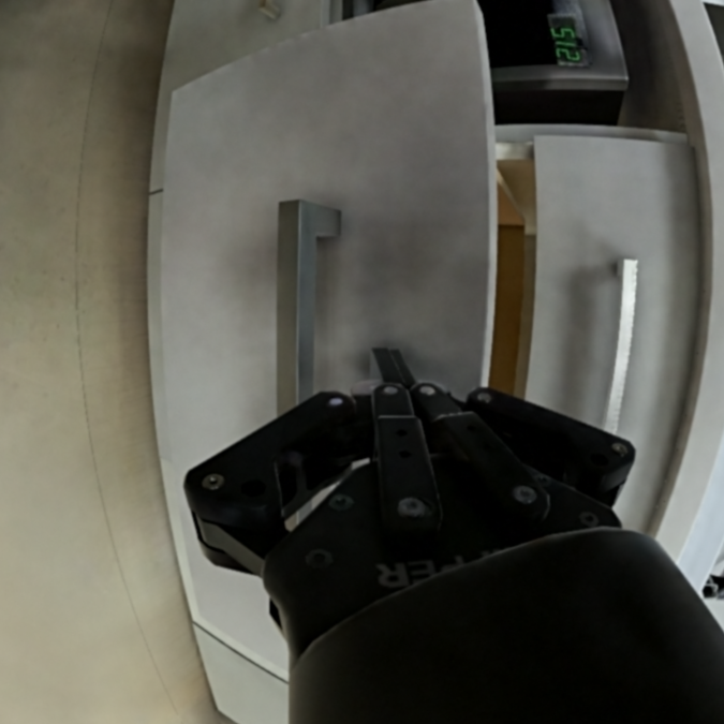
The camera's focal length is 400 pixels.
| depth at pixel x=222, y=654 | 71 centimeters |
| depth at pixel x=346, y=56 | 16 centimeters |
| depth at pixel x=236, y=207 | 21 centimeters |
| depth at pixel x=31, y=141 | 41 centimeters |
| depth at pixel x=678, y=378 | 28 centimeters |
